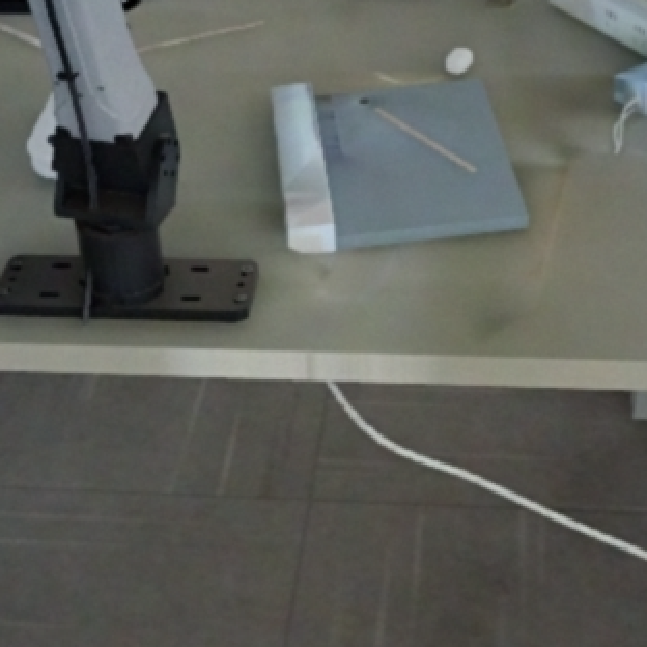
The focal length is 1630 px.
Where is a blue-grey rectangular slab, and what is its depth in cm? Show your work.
Position in the image: (347, 206)
Endpoints: (280, 171), (503, 144)
Span in the image = √((503 - 280)² + (171 - 144)²) = 225 px
Actual span ≈ 19.5 cm
Distance from the camera = focal length × actual span / span in the image = 1630 × 19.5 / 225 = 141.3 cm
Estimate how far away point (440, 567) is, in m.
2.084
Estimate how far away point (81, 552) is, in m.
2.145
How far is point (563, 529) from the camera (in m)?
2.126
